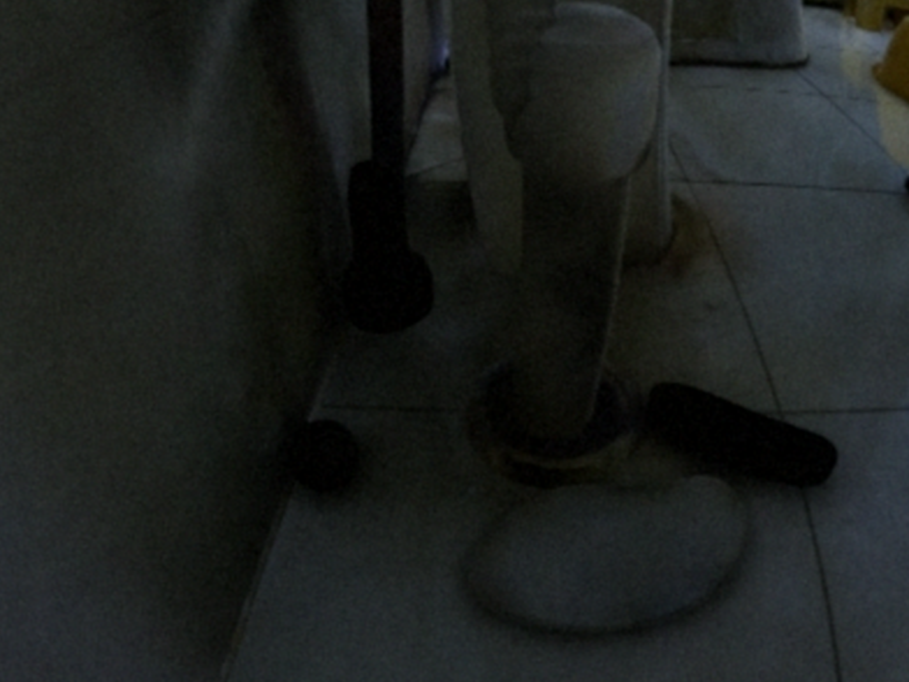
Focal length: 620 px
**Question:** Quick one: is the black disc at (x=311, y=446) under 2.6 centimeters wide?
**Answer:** no

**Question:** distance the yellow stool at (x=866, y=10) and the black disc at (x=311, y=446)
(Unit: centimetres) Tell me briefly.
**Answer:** 151.2 centimeters

